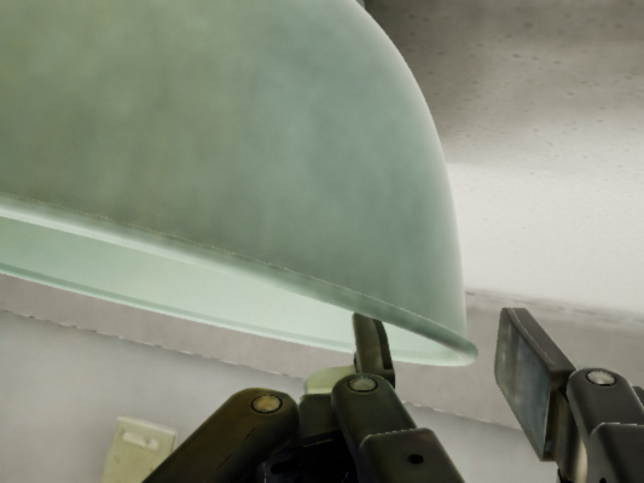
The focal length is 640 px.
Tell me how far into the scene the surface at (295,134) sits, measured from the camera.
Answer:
10.2 cm.
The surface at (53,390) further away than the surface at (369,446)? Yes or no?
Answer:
Yes.
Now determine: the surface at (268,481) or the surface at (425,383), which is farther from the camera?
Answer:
The surface at (425,383).
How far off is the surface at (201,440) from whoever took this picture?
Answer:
10.6 cm.
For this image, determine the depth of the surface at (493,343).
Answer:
53.5 cm.
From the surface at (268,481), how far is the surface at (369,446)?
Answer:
2.6 cm.
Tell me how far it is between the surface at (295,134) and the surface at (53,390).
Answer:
67.5 cm.
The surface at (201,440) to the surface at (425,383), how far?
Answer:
46.0 cm.
